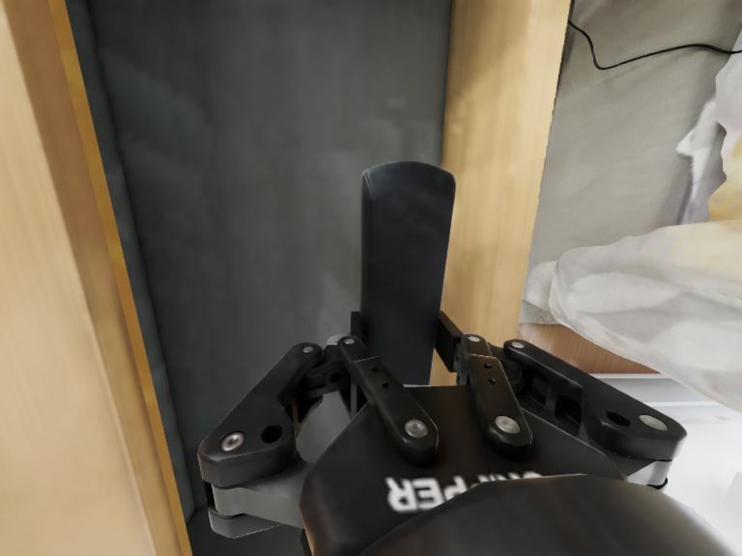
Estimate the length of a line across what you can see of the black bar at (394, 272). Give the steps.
Physical span ≈ 4.8 cm
Edges: (359, 272), (445, 273)
Span in pixels = √((445 - 359)² + (273 - 272)²) = 86 px
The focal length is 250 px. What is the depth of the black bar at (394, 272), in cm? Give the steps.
Distance from the camera = focal length · physical span / span in pixels = 250 · 4.8 / 86 = 14.0 cm
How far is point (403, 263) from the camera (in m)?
0.136
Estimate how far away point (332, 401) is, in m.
0.404
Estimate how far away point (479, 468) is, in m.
0.064
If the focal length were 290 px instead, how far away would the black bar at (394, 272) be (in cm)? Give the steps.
Distance from the camera = focal length · physical span / span in pixels = 290 · 4.8 / 86 = 16.2 cm
